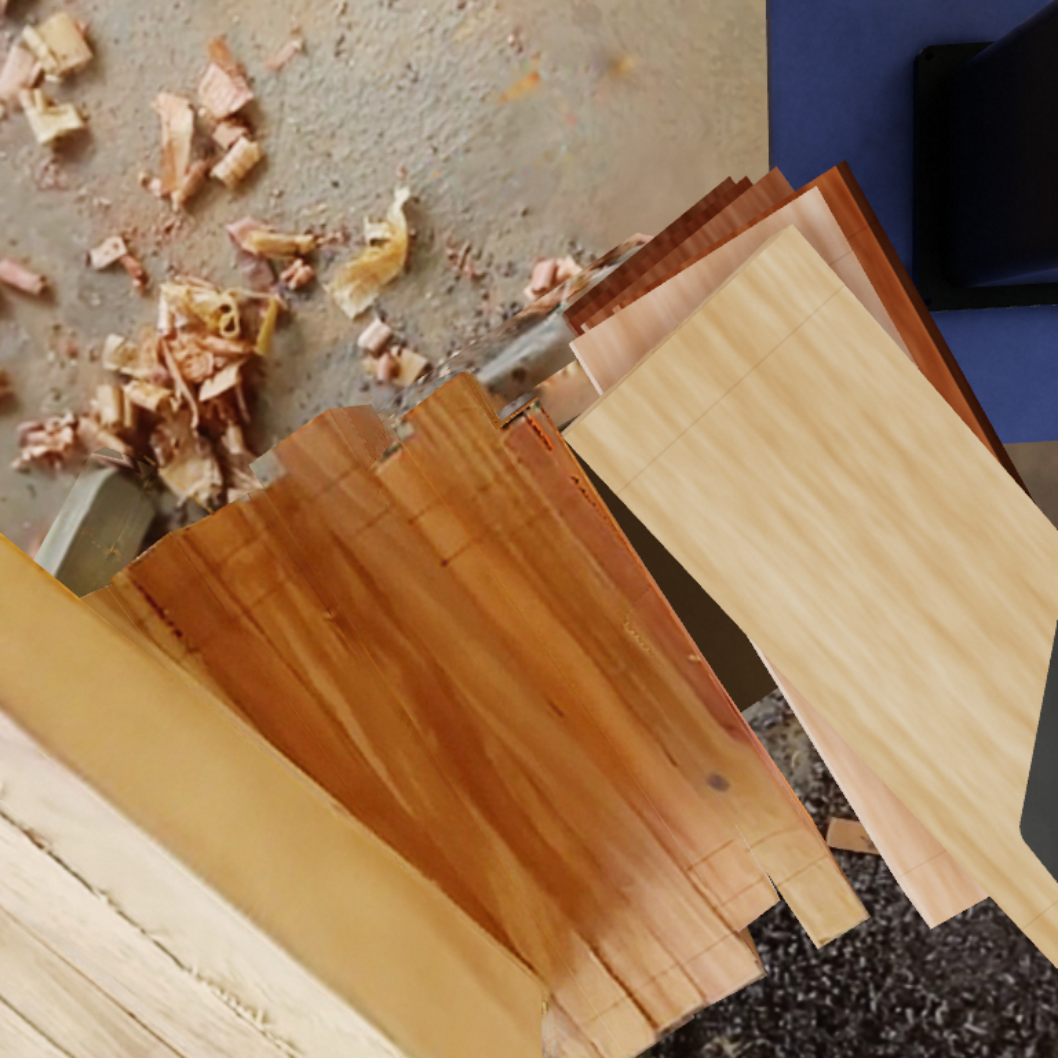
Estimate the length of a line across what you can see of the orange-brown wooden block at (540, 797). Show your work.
Physical span ≈ 23.8 cm
Endpoints: (304, 425), (684, 1023)
Apparent span = √((684 − 304)² + (1023 − 425)²) = 709 px
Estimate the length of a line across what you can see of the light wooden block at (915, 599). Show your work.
Physical span ≈ 7.4 cm
Endpoints: (807, 701), (1028, 495)
Apparent span = √((1028 − 807)² + (701 − 495)²) = 302 px
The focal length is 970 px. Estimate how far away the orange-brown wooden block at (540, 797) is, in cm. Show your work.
Distance from the camera = focal length × physical span / apparent span = 970 × 23.8 / 709 = 32.6 cm
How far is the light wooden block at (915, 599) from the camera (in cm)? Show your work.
Distance from the camera = focal length × physical span / apparent span = 970 × 7.4 / 302 = 23.8 cm
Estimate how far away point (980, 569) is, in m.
0.243
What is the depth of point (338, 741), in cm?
32.4
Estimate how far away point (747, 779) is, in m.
0.318
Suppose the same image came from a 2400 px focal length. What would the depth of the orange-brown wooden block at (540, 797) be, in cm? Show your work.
Distance from the camera = focal length × physical span / apparent span = 2400 × 23.8 / 709 = 80.6 cm
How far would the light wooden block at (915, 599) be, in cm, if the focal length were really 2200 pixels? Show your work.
Distance from the camera = focal length × physical span / apparent span = 2200 × 7.4 / 302 = 53.9 cm
